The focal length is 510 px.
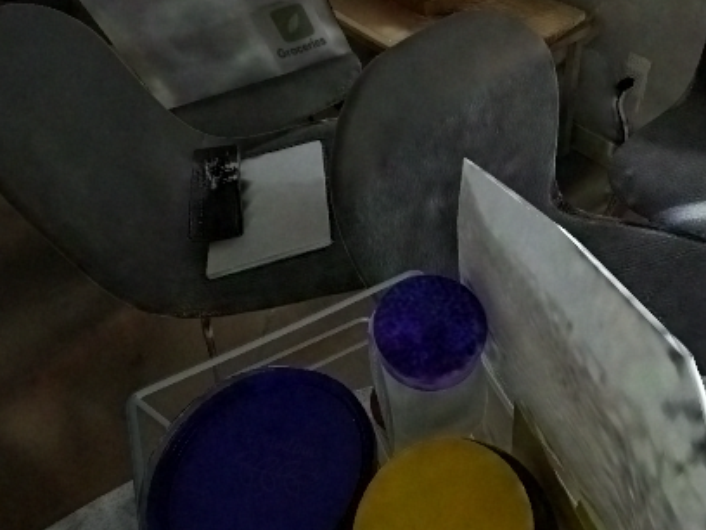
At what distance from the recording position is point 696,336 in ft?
2.036

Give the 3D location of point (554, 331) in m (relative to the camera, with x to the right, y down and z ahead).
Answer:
(0.056, 0.019, 0.132)

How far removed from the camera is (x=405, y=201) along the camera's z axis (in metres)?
0.643

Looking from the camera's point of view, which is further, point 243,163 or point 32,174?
point 243,163

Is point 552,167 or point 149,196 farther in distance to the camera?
point 149,196

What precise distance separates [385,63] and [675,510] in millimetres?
544

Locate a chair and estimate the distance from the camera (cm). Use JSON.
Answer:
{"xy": [77, 163], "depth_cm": 84.2}

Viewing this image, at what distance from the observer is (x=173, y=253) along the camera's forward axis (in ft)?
3.048

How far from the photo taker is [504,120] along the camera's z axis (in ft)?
2.330

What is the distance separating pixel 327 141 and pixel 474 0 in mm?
738

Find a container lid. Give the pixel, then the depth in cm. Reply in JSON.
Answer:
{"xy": [308, 466], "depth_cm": 21.1}

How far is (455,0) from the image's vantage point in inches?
55.92

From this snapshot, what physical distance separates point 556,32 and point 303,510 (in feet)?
4.429

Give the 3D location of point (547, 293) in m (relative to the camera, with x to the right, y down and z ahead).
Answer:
(0.055, 0.008, 0.133)

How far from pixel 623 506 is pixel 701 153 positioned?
3.172 ft

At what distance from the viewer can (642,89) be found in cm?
123.7

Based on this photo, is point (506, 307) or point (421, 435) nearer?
point (506, 307)

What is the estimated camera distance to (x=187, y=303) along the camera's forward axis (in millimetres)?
856

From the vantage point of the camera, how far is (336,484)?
0.667ft
